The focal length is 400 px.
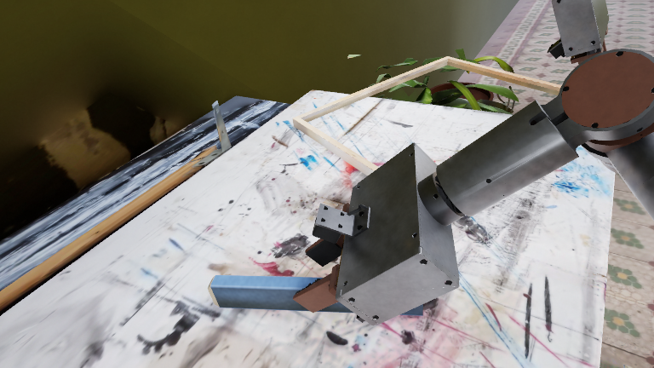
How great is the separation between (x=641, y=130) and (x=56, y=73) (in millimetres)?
774

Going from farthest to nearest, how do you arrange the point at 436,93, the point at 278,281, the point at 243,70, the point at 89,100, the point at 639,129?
the point at 436,93 > the point at 243,70 > the point at 89,100 > the point at 278,281 > the point at 639,129

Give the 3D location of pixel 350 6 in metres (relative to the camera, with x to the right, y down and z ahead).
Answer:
(0.082, -0.623, 1.395)

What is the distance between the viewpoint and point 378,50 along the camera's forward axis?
1.660m

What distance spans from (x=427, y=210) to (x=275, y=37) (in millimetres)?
920

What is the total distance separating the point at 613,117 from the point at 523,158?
0.180 ft

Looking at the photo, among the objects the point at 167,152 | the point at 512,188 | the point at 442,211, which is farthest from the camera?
the point at 167,152

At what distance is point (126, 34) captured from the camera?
740 millimetres

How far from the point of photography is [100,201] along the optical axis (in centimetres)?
68.7

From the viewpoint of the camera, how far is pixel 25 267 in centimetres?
57.1

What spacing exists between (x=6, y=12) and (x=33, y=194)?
28.2 centimetres

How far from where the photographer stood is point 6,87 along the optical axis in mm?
601

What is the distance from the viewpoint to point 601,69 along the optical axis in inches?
10.03

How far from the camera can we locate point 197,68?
89.3cm

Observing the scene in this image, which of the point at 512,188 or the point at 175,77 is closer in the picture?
the point at 512,188

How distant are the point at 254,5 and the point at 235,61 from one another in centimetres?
15.3

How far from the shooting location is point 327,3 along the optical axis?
1.272 m

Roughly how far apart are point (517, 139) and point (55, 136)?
71.8cm

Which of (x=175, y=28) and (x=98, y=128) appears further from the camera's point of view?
(x=175, y=28)

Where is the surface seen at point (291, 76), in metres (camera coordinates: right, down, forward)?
(-0.106, -0.324, 1.194)

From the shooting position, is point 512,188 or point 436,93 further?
point 436,93

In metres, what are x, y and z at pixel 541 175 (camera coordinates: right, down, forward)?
(0.147, -0.006, 0.273)

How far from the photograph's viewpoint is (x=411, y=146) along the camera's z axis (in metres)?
0.374
